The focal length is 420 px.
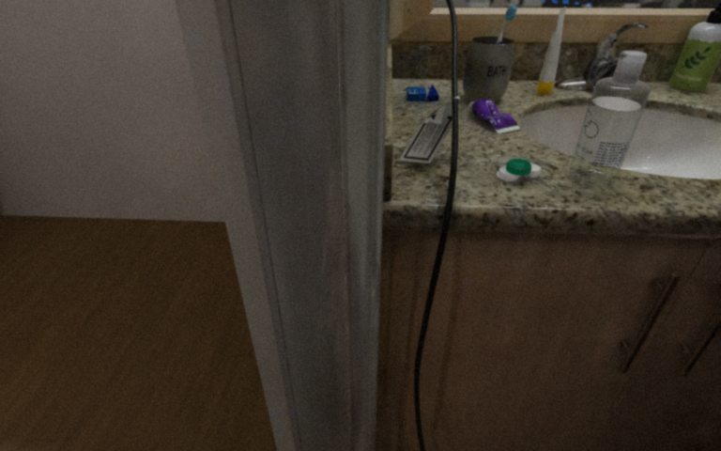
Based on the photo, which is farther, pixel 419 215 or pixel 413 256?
pixel 413 256

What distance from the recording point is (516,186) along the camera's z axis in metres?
0.550

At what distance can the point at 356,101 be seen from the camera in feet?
1.293

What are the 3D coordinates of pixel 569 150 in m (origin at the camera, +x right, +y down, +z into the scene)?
(0.458, -0.164, 0.919)

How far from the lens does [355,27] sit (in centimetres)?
35.8

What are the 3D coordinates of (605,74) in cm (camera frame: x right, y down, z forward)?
(49.2, -30.2, 83.9)

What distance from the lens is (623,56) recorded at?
0.472 meters

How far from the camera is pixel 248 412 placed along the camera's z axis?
46.34 inches

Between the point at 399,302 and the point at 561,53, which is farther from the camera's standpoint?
the point at 561,53

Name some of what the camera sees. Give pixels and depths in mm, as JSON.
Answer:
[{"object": "green soap bottle", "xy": [701, 69], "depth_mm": 841}, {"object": "clear bottle", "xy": [613, 138], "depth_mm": 504}, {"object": "gray cup", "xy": [491, 83], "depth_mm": 781}]

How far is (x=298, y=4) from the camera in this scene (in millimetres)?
342

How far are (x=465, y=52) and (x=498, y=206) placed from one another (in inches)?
21.47

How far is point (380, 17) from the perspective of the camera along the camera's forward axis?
0.349 metres

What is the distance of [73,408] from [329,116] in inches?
50.42

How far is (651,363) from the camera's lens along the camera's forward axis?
68.6 cm

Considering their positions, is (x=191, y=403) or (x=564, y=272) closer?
(x=564, y=272)

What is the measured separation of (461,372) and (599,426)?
312mm

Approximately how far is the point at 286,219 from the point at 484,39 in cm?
58.5
